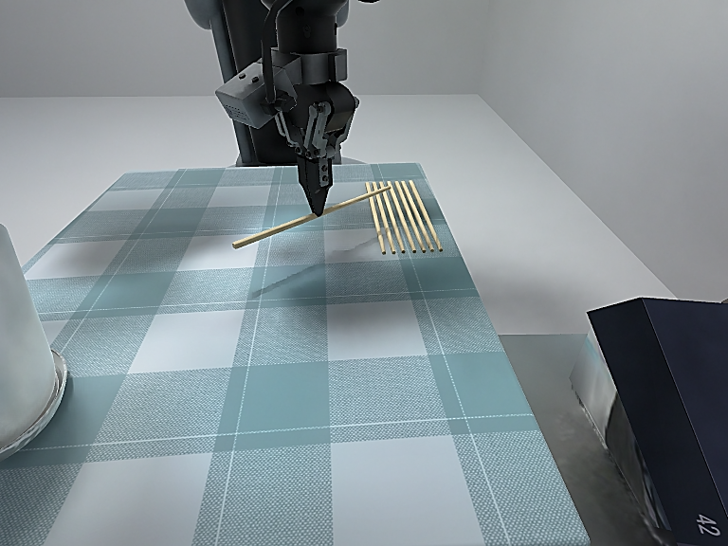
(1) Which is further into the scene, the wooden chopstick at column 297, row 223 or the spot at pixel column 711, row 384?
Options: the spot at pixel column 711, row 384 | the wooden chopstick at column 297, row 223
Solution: the spot at pixel column 711, row 384
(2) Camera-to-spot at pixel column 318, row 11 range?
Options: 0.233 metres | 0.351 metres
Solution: 0.351 metres
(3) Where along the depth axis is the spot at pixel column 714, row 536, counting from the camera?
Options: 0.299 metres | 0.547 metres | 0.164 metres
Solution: 0.547 metres
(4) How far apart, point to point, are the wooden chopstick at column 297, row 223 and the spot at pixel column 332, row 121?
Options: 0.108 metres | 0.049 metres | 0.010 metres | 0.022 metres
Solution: 0.108 metres
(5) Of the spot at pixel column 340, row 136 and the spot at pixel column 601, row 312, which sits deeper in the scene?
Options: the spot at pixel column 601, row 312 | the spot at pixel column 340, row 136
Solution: the spot at pixel column 601, row 312
